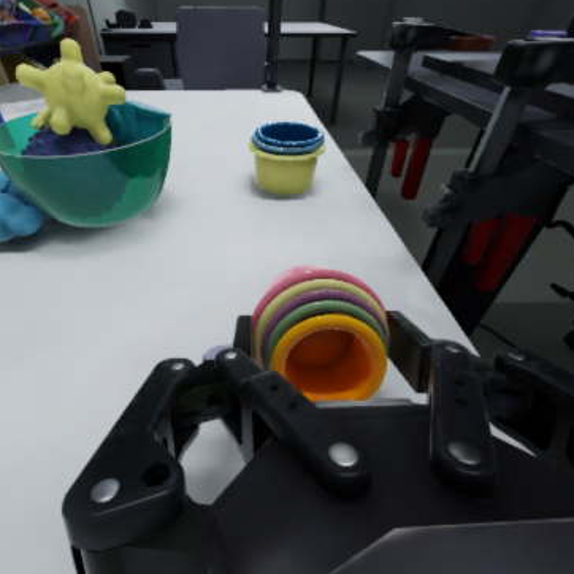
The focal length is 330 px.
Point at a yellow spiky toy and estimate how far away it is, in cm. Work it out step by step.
Location: (86, 95)
Endpoints: (41, 117), (112, 75)
Size in the image = √((112 − 41)² + (117 − 75)²) = 82 px
Actual size ≈ 6.8 cm
Depth = focal length × actual size / size in the image = 330 × 6.8 / 82 = 27.4 cm
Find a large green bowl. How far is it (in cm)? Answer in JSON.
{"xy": [64, 197], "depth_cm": 25.6}
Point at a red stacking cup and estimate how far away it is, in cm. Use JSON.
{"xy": [279, 286], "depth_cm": 15.3}
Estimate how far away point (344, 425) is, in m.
0.085
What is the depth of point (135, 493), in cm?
6.5
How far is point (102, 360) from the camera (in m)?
0.199
